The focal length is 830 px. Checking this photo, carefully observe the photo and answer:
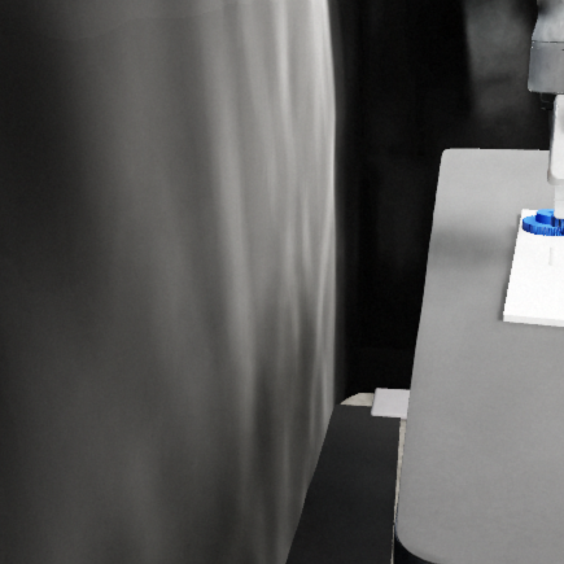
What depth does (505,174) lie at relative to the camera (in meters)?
1.28

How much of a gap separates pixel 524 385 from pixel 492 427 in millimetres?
69

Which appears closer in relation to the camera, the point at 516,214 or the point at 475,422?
the point at 475,422

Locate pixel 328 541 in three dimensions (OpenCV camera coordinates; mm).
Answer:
(96, 531, 1708)

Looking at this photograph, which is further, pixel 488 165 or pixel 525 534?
pixel 488 165

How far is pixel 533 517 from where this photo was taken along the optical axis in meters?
0.43

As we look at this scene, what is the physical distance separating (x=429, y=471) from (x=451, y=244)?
0.48m

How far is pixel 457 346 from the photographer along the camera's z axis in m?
0.65

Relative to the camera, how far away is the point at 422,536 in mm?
423

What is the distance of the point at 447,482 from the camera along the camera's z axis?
46.8 centimetres

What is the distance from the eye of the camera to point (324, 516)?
1.79m

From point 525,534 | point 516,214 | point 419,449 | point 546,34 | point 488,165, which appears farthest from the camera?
point 488,165

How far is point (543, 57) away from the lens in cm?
76.3

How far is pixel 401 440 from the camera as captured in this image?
2114 mm

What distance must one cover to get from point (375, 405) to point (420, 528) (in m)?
1.85

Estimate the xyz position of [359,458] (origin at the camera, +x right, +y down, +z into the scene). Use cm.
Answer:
(18.9, 42.6, 201.2)

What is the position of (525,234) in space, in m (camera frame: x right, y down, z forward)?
(0.276, -0.054, 0.934)

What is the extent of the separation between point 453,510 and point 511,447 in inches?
3.13

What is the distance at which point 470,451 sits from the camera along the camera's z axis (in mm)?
500

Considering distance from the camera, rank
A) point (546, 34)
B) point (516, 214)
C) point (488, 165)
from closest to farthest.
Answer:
1. point (546, 34)
2. point (516, 214)
3. point (488, 165)

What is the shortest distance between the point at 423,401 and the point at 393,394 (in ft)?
5.83

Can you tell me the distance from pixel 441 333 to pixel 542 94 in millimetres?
278

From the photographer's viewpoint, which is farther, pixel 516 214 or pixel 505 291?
pixel 516 214
